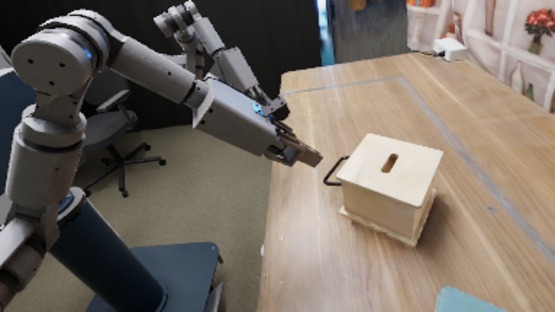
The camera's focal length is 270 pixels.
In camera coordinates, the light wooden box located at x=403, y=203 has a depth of 43.9 cm.
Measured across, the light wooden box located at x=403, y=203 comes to 20.0 cm.
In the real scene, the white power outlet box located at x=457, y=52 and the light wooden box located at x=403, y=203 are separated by 85.1 cm, point to point.
